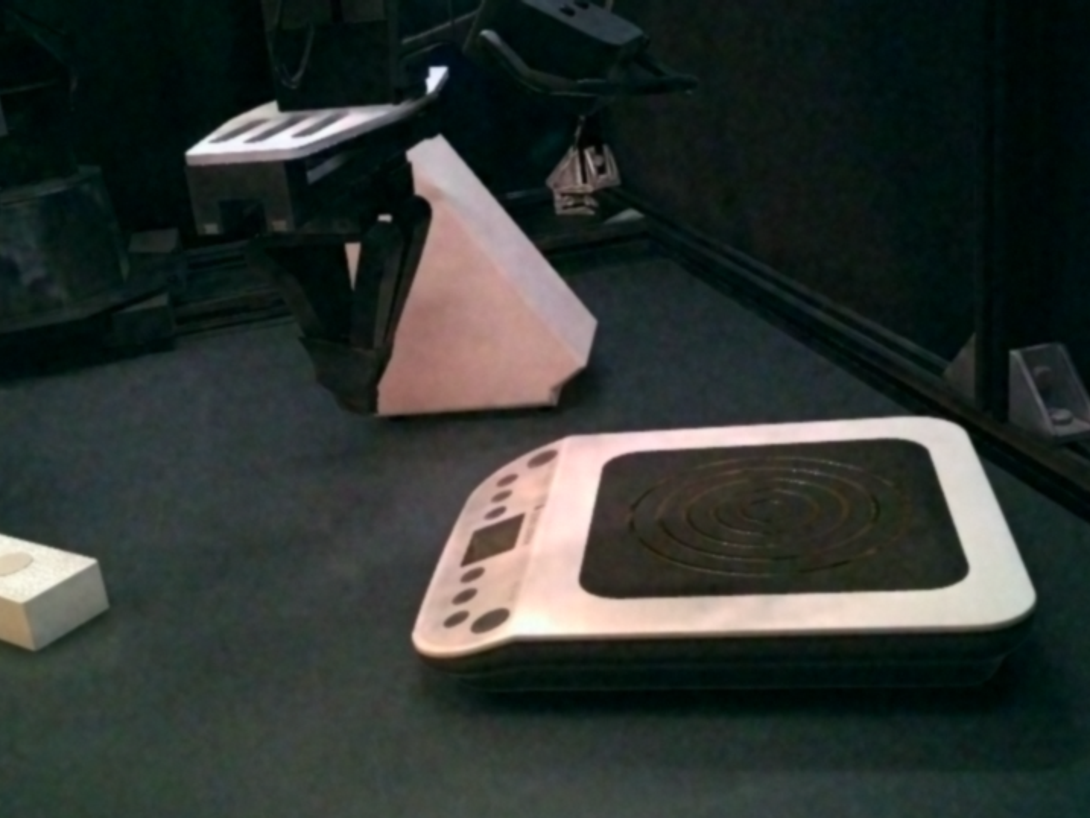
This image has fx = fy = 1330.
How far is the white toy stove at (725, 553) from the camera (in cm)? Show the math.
Actual size ≈ 18.3 cm
Edge pixels: (441, 557), (1018, 550)
Size in pixels = √((1018 - 441)² + (557 - 550)²) = 577 px
Depth = focal length · actual size / size in pixels = 1330 · 18.3 / 577 = 42.2 cm
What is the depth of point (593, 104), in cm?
42.1
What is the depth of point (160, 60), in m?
1.03
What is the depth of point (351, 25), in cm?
44.4
